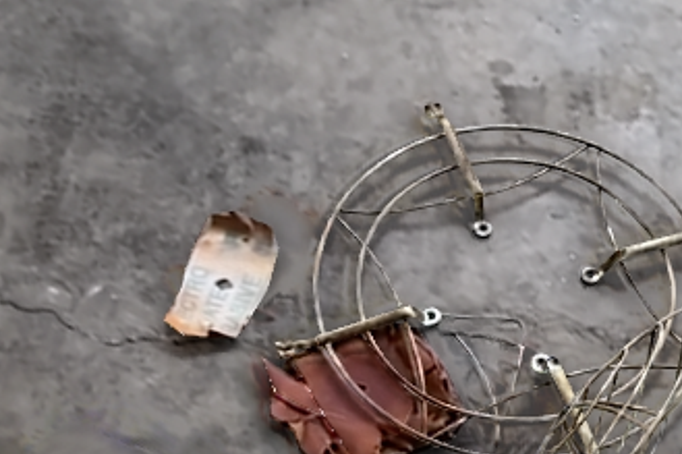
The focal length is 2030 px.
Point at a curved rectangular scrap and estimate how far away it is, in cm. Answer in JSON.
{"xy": [216, 260], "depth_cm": 118.5}
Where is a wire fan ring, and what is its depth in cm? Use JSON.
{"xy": [285, 349], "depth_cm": 114.3}
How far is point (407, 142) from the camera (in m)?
1.248
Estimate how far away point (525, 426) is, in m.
1.147
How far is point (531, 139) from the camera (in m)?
1.257
